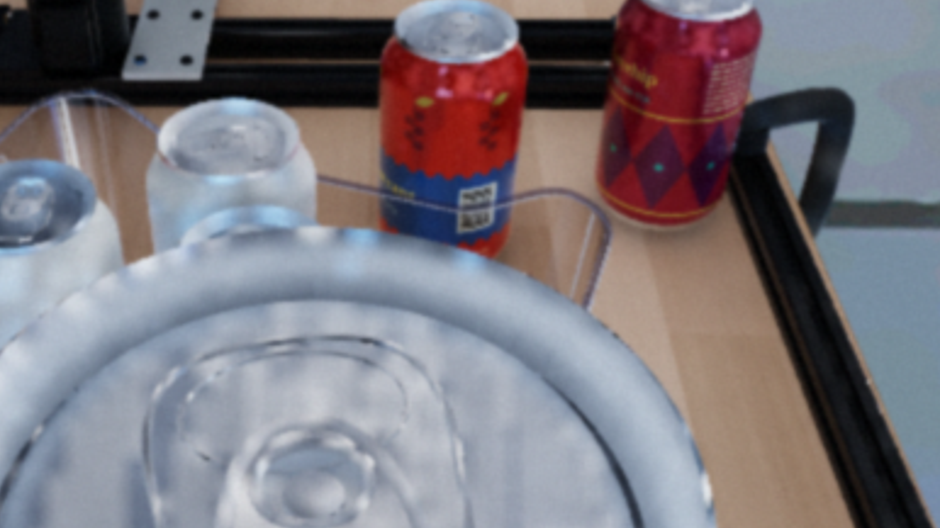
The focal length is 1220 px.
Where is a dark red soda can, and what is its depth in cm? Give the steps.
Location: (695, 103)
Opposite edges: (607, 80), (742, 110)
Apparent size = sqrt((742 - 607)^2 + (110 - 80)^2) = 138 px
Physical size ≈ 6.4 cm
Distance = focal length * physical size / apparent size = 1220 * 6.4 / 138 = 56.6 cm
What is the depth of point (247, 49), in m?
0.75
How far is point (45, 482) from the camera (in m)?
0.09
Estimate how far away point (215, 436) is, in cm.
9.2
